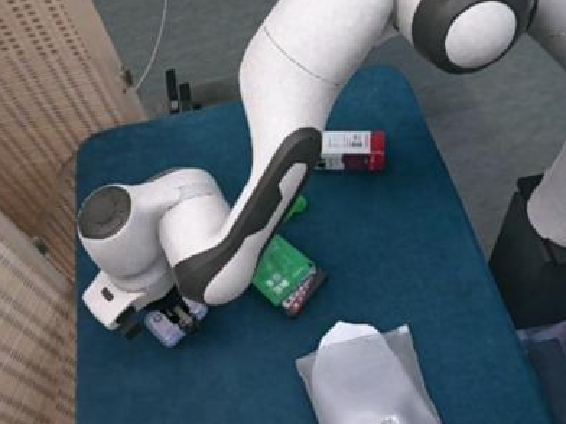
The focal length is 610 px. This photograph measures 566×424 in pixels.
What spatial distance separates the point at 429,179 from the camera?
112.5cm

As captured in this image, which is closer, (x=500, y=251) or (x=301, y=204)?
(x=301, y=204)

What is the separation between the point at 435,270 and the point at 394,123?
323 millimetres

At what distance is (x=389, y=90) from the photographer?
1.246 meters

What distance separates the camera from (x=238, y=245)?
671 millimetres

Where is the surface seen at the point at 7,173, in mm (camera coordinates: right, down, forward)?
(-646, -90, 1399)

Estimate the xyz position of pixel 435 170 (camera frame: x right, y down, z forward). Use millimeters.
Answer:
(283, -77, 1133)

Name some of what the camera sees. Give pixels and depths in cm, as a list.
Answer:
- white bag (377, 385): 88.6 cm

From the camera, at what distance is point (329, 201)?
1126mm

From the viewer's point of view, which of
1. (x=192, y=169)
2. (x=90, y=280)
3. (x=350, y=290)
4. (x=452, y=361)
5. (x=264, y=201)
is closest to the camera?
(x=264, y=201)

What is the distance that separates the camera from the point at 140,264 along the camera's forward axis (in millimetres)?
735

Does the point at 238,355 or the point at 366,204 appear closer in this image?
the point at 238,355

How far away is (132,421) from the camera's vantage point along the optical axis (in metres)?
0.963

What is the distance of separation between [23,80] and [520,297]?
1053 mm

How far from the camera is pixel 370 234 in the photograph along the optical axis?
1082 millimetres

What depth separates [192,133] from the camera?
49.17 inches

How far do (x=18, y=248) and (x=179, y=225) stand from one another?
0.396 metres

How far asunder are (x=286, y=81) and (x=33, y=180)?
103.0cm
